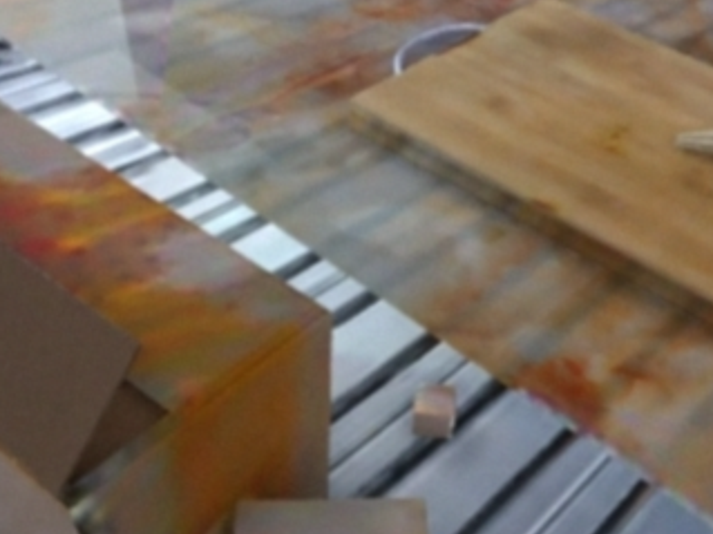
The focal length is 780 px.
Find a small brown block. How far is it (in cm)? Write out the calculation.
Location: (432, 407)
Opposite edges: (431, 437), (436, 384)
Span in the image = √((436 − 431)² + (437 − 384)²) = 53 px
Physical span ≈ 2.3 cm
Depth = focal length × physical span / span in the image = 780 × 2.3 / 53 = 33.8 cm
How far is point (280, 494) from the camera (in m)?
0.263
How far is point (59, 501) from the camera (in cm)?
17.5
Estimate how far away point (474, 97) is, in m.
0.496
